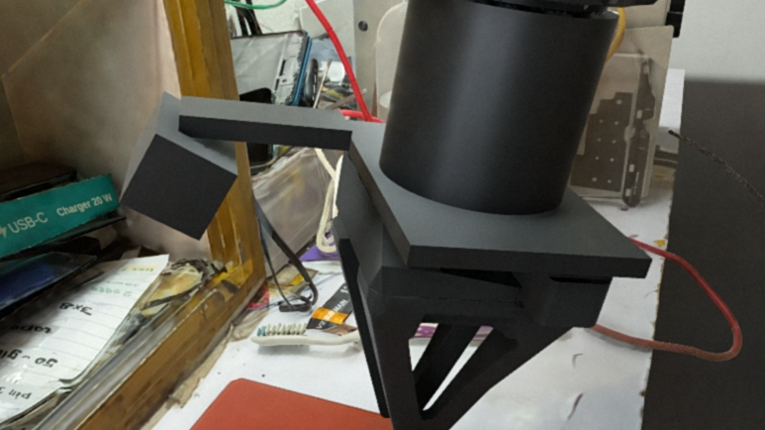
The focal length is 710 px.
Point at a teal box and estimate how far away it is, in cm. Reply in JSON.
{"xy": [34, 219], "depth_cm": 42.9}
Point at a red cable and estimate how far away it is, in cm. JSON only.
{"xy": [722, 307], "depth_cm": 46.0}
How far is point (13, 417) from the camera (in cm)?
35.5
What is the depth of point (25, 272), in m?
0.407
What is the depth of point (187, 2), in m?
0.376
